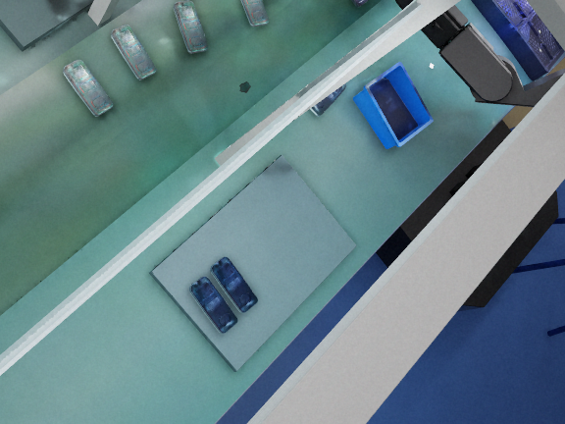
Camera distance of the grey tray at [306, 240]? Measure in m. Digits only.
=> 1.65
Give me the direct distance from the grey phone at [193, 23] to point [218, 68]. Measure in m. Digits only.
=> 0.11
Compared with point [309, 421], is the blue parts bin at [399, 82] closer to the camera?
=> No
how far is the grey tray at [306, 240] from the blue parts bin at [399, 82] in real life
Measure in m. Digits only.
=> 0.46
I'd like the distance from the camera to point [218, 68]. Measure in m. Digits only.
=> 1.67
What is the distance between the camera and the grey phone at [193, 23]? Measure in m. Digits only.
=> 1.66
